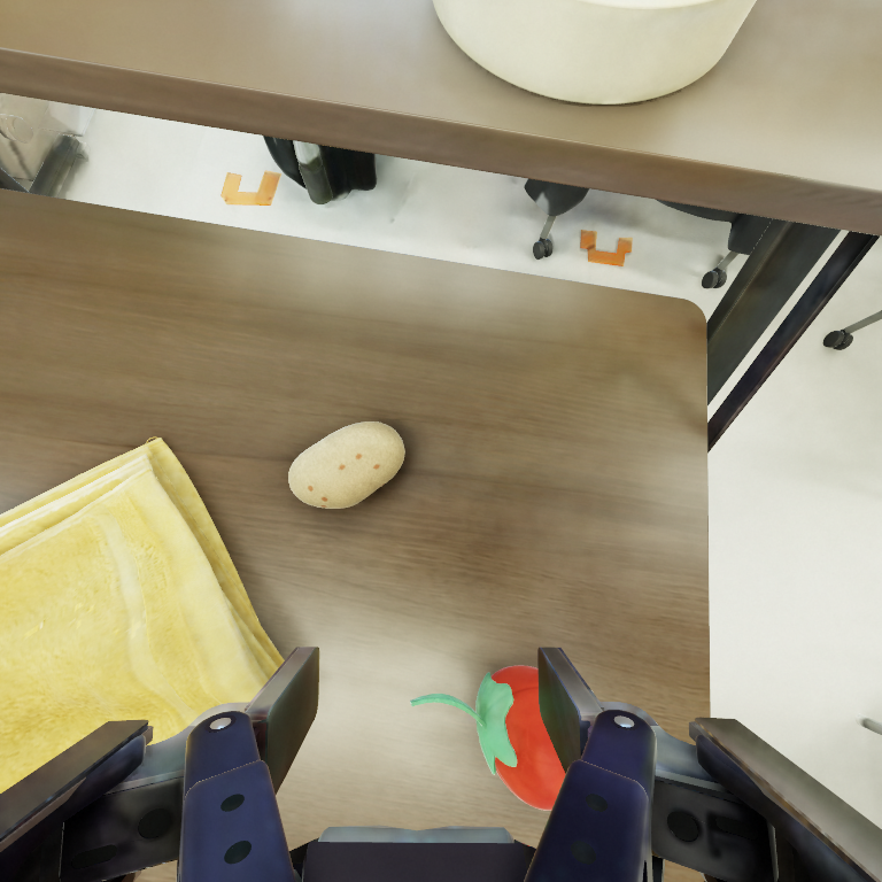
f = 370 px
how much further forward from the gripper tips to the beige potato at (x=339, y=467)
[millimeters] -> 49 mm.
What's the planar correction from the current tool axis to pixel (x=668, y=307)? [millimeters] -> Right: 162 mm / up: 184 mm.
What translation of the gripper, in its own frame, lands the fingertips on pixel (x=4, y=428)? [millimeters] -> Left: 257 mm / up: 96 mm / forward: 80 mm.
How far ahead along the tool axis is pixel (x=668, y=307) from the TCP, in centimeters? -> 11 cm.
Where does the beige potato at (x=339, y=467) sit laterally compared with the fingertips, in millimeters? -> Left: 48 mm.
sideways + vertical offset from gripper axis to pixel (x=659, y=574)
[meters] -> Right: 0.13 m / up: 0.01 m.
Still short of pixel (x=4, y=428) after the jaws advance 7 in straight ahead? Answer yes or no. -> No.
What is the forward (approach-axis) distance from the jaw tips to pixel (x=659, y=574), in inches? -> 3 in.
